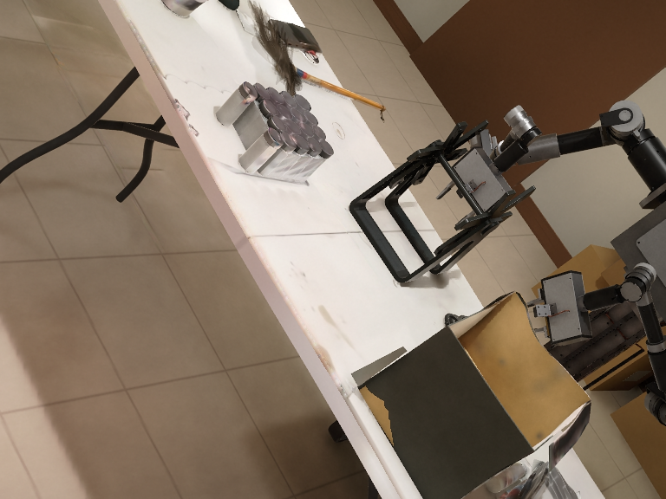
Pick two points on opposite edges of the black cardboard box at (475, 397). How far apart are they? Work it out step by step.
Actual size ≈ 27.2 cm
Edge pixels: (440, 330), (511, 465)
Size in pixels = √((511 - 440)² + (465 - 330)²) = 153 px
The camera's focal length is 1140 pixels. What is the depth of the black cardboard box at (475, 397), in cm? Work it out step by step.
Depth = focal length · actual size / size in pixels = 1140 · 27.2 / 153 = 202.7 cm
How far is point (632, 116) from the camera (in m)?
2.878
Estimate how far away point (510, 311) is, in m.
2.332
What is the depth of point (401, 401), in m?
2.136
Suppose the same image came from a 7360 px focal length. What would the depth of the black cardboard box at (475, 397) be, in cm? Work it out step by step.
Depth = focal length · actual size / size in pixels = 7360 · 27.2 / 153 = 1308.4 cm
